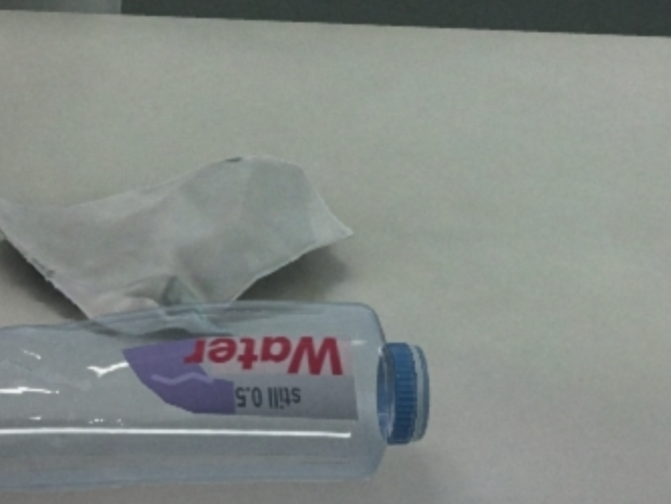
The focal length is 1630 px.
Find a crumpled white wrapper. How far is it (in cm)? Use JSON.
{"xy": [236, 234], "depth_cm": 62.6}
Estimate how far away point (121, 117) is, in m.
0.771
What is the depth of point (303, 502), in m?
0.532
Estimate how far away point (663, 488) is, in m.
0.563
